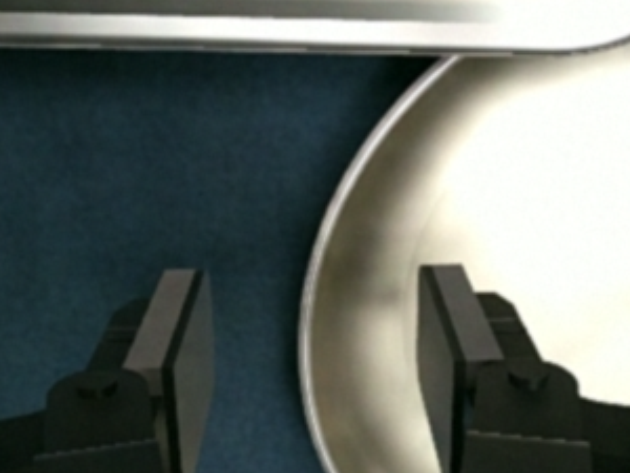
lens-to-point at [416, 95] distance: 15.7 cm
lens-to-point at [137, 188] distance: 17.3 cm
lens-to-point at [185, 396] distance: 13.1 cm
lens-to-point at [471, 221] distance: 17.8 cm
